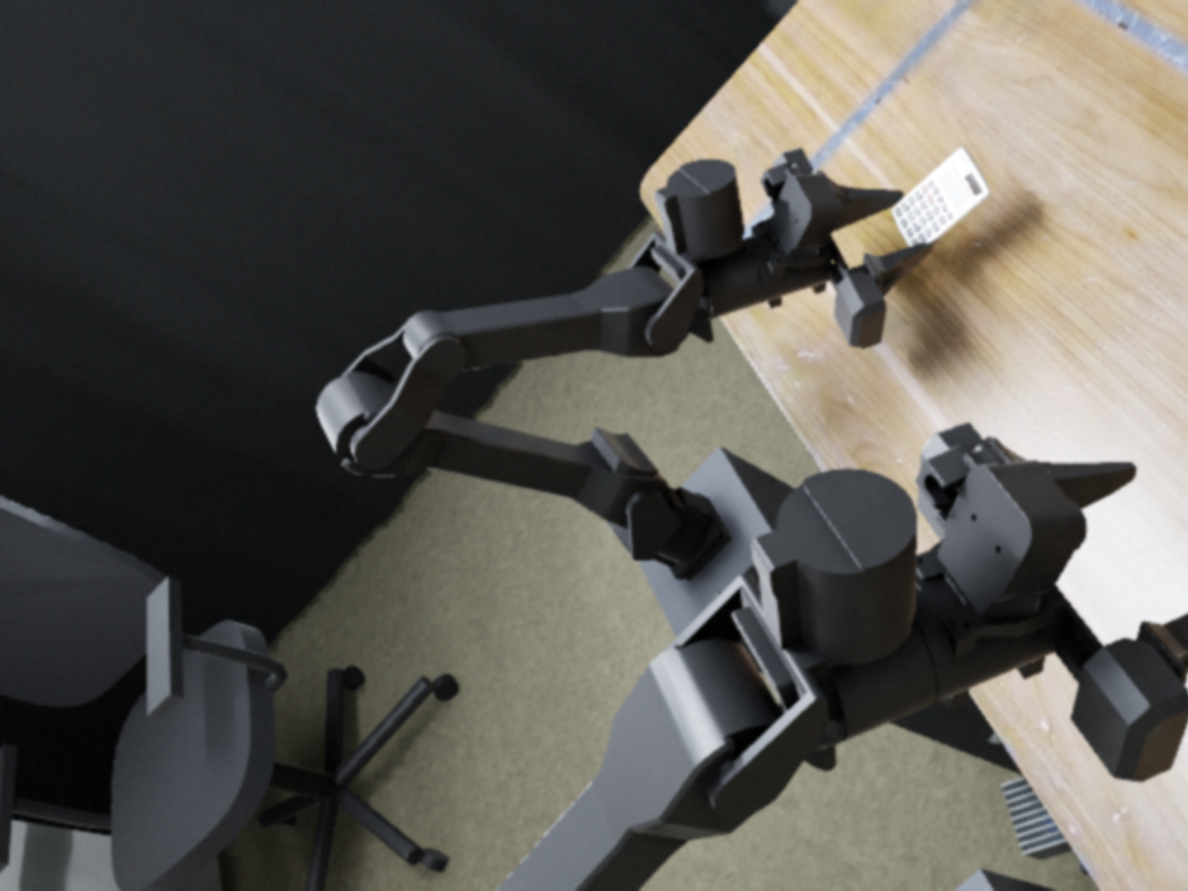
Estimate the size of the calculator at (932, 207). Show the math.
True size: about 8.6 cm
Edge pixels: (902, 234), (978, 168)
Apparent size = sqrt((978 - 902)^2 + (234 - 168)^2) = 101 px
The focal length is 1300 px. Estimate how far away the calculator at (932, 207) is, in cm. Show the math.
Depth = focal length * true size / apparent size = 1300 * 8.6 / 101 = 110.7 cm
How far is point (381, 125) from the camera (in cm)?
260.3
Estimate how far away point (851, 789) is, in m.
2.08
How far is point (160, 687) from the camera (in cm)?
225.0
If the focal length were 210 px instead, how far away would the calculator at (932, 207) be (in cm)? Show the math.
Depth = focal length * true size / apparent size = 210 * 8.6 / 101 = 17.9 cm
